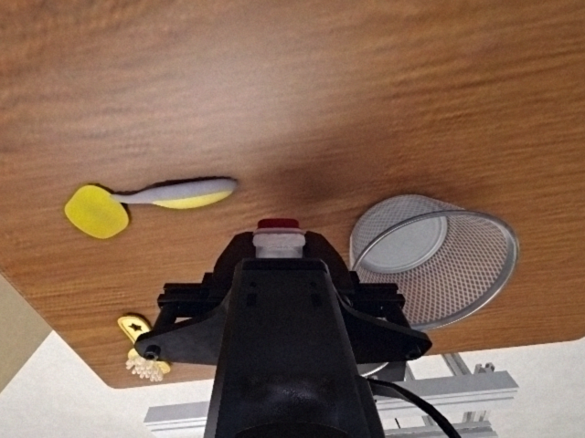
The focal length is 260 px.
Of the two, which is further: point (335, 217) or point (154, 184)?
point (335, 217)

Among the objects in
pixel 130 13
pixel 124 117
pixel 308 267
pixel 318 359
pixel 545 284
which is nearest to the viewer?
pixel 318 359

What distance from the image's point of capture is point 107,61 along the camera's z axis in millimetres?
151

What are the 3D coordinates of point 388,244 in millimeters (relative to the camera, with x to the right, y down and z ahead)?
(84, 22, 237)

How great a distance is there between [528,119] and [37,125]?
0.340 meters

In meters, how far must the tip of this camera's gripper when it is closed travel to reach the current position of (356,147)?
0.096

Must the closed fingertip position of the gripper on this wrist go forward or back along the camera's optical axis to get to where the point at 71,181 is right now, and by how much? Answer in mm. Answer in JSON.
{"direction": "forward", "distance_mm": 37}

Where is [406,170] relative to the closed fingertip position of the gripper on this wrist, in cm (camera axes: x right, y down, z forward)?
(9.4, -5.2, 5.4)

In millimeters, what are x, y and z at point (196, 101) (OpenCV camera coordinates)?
(-65, -78, 167)

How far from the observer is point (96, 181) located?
0.188 metres

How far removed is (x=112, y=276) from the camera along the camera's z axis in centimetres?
23.7

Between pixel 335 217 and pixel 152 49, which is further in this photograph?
pixel 335 217

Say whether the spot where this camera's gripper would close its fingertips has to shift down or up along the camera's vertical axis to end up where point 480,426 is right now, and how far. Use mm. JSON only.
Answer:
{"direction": "down", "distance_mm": 288}

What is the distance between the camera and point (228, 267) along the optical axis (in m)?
0.109

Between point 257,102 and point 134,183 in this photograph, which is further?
point 134,183

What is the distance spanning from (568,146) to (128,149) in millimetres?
319

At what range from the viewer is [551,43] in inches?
6.69

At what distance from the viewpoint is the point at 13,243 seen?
8.27 inches

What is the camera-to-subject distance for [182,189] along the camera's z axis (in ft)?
0.601

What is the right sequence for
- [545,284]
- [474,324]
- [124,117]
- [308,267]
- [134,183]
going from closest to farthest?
[308,267], [124,117], [134,183], [545,284], [474,324]

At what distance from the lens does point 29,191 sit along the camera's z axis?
188 mm

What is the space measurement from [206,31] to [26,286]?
0.959 feet

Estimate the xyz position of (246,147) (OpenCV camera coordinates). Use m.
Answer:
(-0.035, -0.052, 0.185)

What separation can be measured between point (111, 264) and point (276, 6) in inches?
9.63

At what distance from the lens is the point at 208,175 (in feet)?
0.635

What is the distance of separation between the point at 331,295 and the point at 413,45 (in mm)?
169

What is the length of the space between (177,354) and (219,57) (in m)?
0.163
